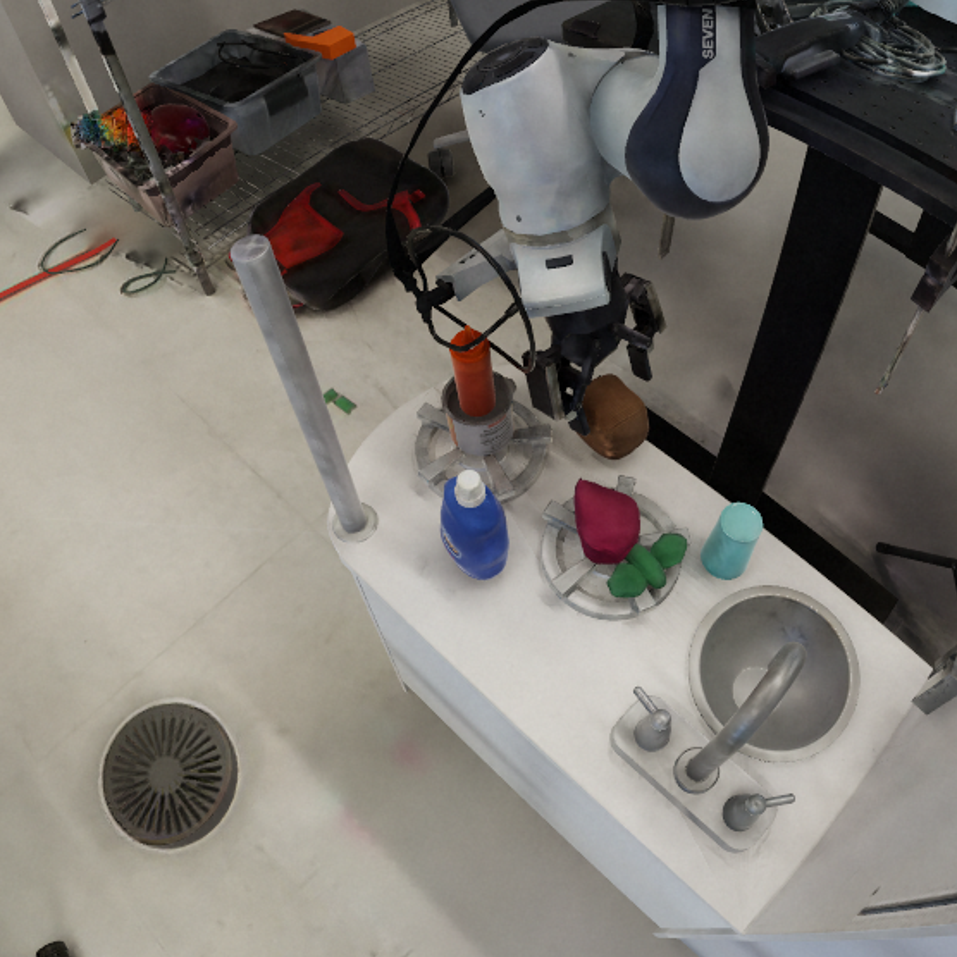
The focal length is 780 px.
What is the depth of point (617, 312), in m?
0.598
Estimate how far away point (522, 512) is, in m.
0.731
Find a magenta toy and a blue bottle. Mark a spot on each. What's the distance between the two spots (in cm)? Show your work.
Magenta toy: at (605, 518), depth ≈ 64.2 cm
Blue bottle: at (465, 544), depth ≈ 64.6 cm
Gap in the image plane ≈ 12.1 cm
Depth gap = 64.6 - 64.2 = 0.4 cm
Straight-line distance = √(gap in the image plane² + depth gap²) = √(12.1² + 0.4²) = 12.1 cm
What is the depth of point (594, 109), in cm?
48.1
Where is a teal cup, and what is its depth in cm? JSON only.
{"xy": [727, 549], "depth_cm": 62.8}
